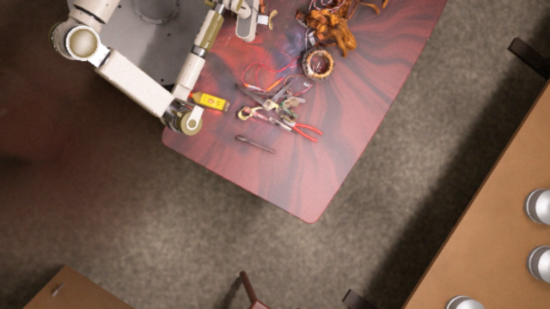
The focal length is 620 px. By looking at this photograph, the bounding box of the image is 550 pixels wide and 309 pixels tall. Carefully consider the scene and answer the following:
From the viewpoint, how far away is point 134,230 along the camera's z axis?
282.0cm

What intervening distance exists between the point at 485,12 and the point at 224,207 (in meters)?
1.613

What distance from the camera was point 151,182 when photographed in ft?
9.296

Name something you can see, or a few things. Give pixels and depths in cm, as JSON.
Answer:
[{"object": "stator", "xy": [324, 75], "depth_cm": 216.6}, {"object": "scissors", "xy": [266, 104], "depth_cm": 216.4}, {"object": "red handled pliers", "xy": [294, 124], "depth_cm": 219.8}]

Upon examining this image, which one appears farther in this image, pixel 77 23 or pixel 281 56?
pixel 281 56

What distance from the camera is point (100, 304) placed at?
2.505m

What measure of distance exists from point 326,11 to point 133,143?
1156 millimetres

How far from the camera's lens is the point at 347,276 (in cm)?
298.3

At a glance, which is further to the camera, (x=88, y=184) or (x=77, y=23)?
(x=88, y=184)

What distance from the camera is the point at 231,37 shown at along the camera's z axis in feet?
7.132

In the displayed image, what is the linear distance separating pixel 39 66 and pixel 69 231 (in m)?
0.743

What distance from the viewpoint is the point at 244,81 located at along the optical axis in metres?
2.181

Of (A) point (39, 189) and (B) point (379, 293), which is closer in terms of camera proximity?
(A) point (39, 189)

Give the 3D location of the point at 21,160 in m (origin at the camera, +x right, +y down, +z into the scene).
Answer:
(-1.119, 0.025, 2.741)

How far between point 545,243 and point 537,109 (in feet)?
1.668

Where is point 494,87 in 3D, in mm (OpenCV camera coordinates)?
(1098, -337, 3111)

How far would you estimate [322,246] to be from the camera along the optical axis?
2.963 m

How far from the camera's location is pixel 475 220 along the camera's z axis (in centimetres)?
231.0
